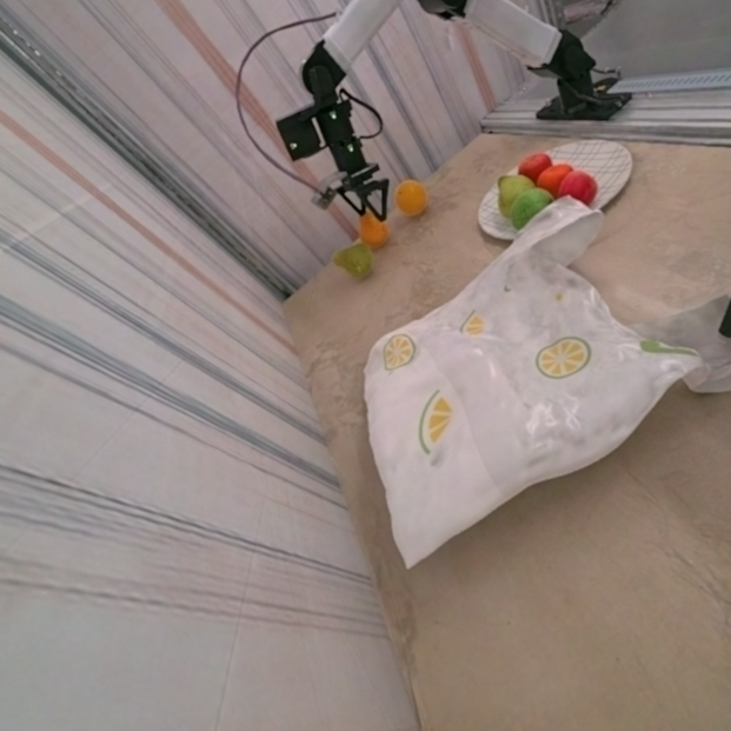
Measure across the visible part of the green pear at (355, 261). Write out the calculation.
True size ≈ 7.3 cm
Edges: (340, 267), (371, 255)
Size in pixels = sqrt((371 - 340)^2 + (267 - 255)^2) = 33 px
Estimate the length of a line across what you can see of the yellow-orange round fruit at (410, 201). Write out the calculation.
True size ≈ 7.6 cm
Edges: (410, 180), (410, 215)
Size in pixels = 215 - 180 = 35 px
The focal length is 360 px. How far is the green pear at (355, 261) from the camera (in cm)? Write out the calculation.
Distance = focal length * true size / size in pixels = 360 * 7.3 / 33 = 79.6 cm
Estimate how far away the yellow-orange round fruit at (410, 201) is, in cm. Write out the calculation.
Distance = focal length * true size / size in pixels = 360 * 7.6 / 35 = 78.2 cm
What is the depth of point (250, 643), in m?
0.234
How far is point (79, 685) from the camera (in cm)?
15.8
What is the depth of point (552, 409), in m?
0.329
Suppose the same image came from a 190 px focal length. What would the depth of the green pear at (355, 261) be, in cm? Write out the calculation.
Distance = focal length * true size / size in pixels = 190 * 7.3 / 33 = 42.0 cm
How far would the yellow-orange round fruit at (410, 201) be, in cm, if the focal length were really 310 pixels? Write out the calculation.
Distance = focal length * true size / size in pixels = 310 * 7.6 / 35 = 67.3 cm
